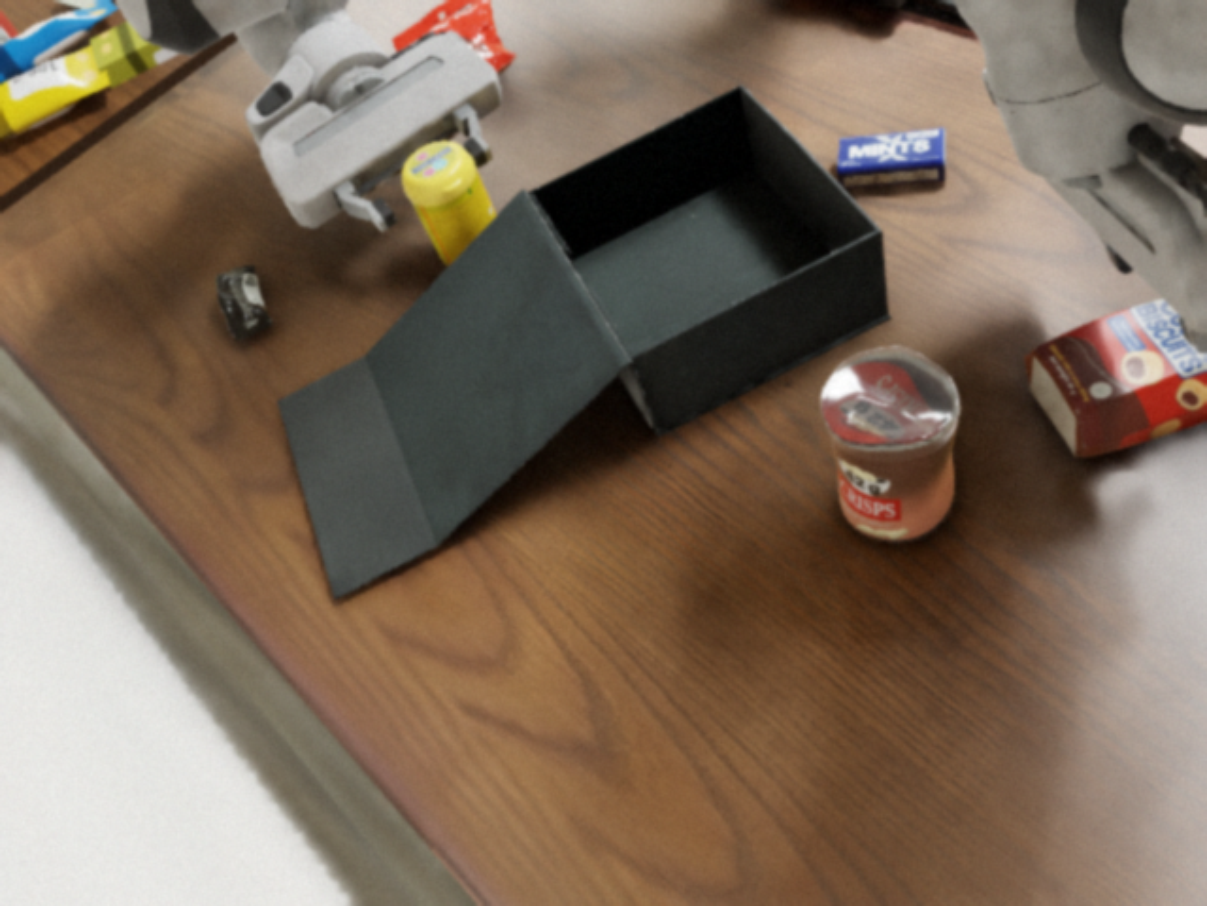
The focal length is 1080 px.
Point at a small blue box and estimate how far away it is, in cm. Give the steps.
Pixel: (862, 161)
Edge pixels: (837, 163), (944, 154)
Size in the image = sqrt((944 - 837)^2 + (163 - 154)^2) = 107 px
True size ≈ 7.7 cm
Depth = focal length * true size / size in the image = 1080 * 7.7 / 107 = 77.7 cm
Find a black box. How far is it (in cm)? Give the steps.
Pixel: (702, 274)
Edge pixels: (294, 462), (842, 186)
Size in the image = sqrt((842 - 294)^2 + (462 - 186)^2) = 614 px
True size ≈ 44.0 cm
Depth = focal length * true size / size in the image = 1080 * 44.0 / 614 = 77.4 cm
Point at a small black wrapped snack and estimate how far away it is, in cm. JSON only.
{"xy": [248, 310], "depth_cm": 90.1}
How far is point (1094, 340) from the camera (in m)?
0.640
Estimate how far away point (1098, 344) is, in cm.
63.7
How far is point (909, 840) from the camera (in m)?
0.548
